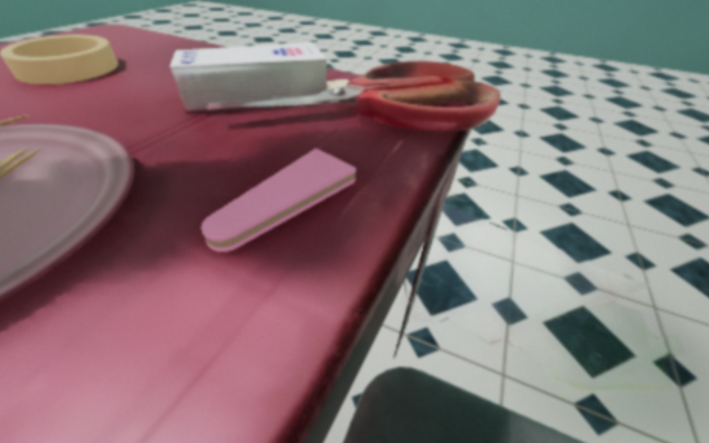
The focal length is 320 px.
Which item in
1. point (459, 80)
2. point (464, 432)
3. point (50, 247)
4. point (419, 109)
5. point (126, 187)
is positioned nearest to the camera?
point (50, 247)

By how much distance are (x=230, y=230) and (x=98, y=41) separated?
28.9 cm

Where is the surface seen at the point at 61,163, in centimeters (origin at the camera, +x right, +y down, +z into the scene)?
(-16.0, -3.1, 17.0)

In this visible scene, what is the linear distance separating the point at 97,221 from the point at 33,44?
10.83 inches

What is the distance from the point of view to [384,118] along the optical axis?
22.2cm

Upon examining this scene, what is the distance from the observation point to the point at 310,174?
161 mm

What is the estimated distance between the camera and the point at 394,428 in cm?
33.2

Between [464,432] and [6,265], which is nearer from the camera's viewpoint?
[6,265]

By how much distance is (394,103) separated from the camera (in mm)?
215

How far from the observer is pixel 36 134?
18.1 centimetres

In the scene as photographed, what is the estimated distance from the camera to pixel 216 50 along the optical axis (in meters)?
0.232

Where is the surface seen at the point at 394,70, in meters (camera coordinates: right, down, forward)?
(0.034, -0.130, 0.278)

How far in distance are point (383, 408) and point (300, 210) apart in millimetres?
294

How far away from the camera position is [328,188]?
0.524 feet

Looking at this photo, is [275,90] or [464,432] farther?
[464,432]

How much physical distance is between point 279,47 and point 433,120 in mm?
132

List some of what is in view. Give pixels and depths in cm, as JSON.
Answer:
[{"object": "red handled scissors", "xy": [381, 94], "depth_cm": 22.7}, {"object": "beige tape roll", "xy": [62, 66], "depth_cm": 25.0}, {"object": "plate", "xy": [94, 181], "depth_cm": 15.9}, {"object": "pink sanding block", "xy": [249, 209], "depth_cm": 13.9}]

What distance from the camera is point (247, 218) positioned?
134 millimetres
